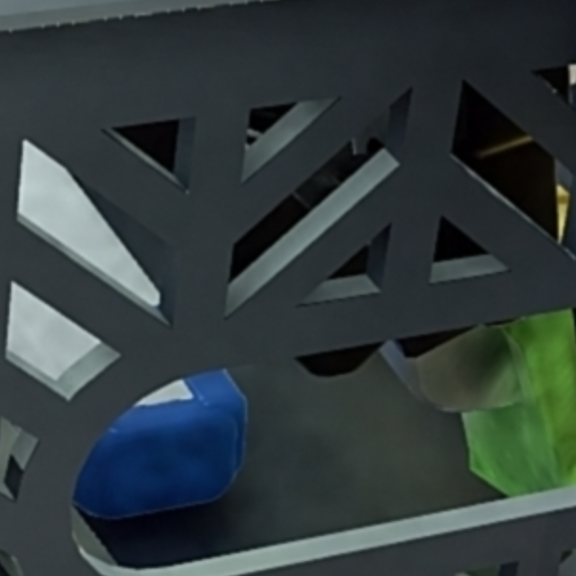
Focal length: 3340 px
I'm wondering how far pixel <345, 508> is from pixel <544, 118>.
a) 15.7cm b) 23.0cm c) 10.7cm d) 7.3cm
a) 15.7cm
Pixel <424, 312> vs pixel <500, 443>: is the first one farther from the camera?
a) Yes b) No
b) No
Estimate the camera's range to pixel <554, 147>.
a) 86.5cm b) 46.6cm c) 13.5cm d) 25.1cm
d) 25.1cm
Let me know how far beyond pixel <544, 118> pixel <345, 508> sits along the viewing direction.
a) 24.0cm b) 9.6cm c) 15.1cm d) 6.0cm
c) 15.1cm
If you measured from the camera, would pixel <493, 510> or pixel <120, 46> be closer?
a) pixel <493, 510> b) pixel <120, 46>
b) pixel <120, 46>
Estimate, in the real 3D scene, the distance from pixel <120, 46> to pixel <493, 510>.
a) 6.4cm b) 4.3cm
a) 6.4cm
